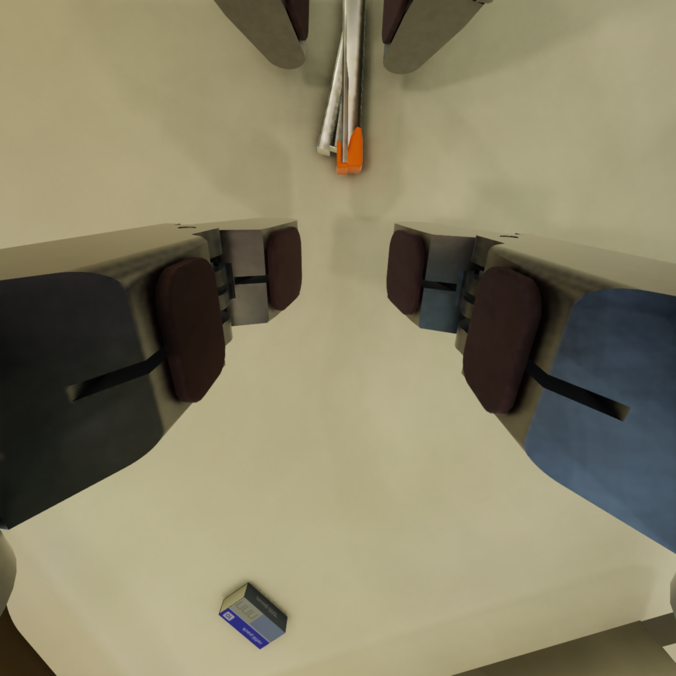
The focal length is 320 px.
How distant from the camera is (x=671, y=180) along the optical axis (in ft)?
0.708

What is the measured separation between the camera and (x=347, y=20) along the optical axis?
0.597 feet

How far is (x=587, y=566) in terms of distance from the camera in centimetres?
29.1

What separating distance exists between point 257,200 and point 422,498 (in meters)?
0.272

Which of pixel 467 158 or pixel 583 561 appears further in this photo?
pixel 583 561

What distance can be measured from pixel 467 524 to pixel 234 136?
35.6 centimetres

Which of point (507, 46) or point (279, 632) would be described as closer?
point (507, 46)

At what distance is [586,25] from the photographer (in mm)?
195

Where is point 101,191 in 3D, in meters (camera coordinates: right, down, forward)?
(-0.162, -0.100, 0.217)

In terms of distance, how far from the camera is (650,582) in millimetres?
296

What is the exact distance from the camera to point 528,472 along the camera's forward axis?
0.268 meters

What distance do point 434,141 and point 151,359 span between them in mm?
224

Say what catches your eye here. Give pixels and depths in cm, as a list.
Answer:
- silver stapler (339, 90): 19.1 cm
- blue staple box (262, 628): 28.9 cm

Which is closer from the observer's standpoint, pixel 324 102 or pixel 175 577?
pixel 324 102

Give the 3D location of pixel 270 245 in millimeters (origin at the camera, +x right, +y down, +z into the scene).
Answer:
(-23, -32, 109)

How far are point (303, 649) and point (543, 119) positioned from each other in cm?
49.4

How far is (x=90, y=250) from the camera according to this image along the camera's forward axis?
5.8 cm

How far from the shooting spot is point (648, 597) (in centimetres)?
30.0
